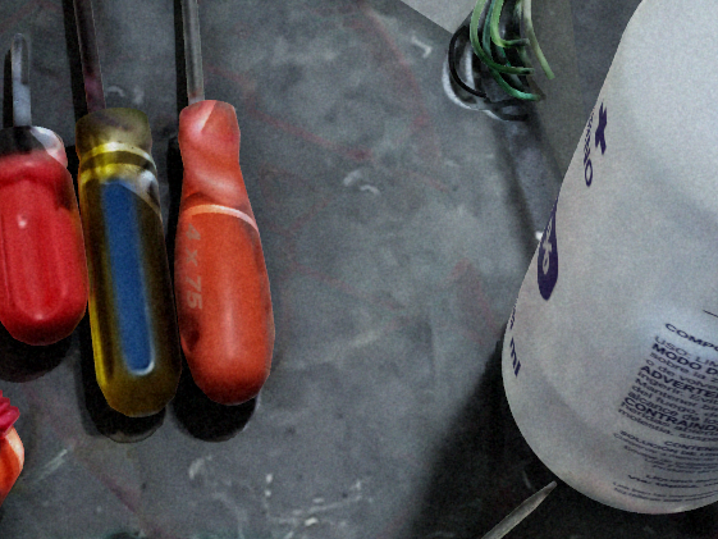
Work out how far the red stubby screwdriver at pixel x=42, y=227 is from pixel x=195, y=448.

roughly 79 millimeters

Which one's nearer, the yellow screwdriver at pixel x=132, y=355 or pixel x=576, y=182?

pixel x=576, y=182

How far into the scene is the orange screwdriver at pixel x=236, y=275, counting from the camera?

roughly 649 millimeters

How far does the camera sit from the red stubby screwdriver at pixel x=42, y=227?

roughly 648 millimeters

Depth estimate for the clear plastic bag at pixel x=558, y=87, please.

roughly 697 millimeters

